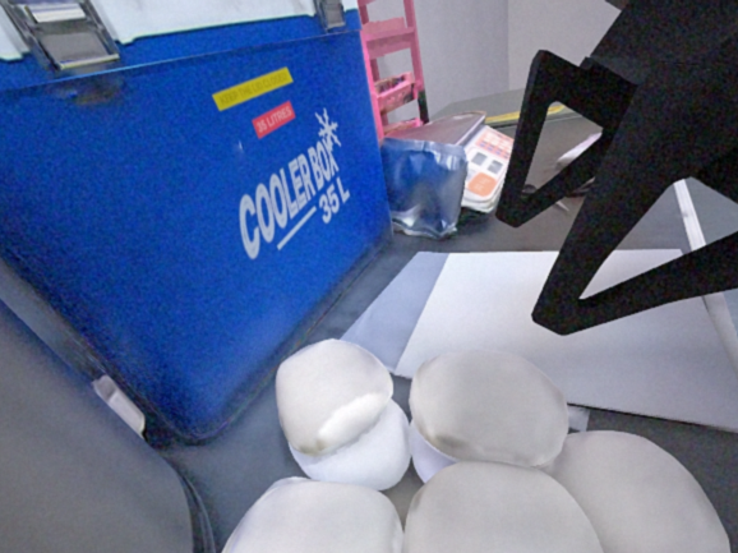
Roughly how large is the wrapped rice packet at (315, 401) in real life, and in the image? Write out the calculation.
Real size ≈ 8.9 cm
Opposite edges: (280, 425), (378, 360)
Size in the image = √((378 - 280)² + (425 - 360)²) = 118 px
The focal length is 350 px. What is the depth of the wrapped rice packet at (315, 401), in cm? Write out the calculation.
Distance from the camera = focal length · real size / size in the image = 350 · 8.9 / 118 = 26.4 cm
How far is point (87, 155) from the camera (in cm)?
23.0
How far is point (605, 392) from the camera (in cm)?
28.4
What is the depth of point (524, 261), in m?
0.462
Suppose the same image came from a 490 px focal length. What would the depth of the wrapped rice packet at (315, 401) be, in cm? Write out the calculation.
Distance from the camera = focal length · real size / size in the image = 490 · 8.9 / 118 = 37.0 cm
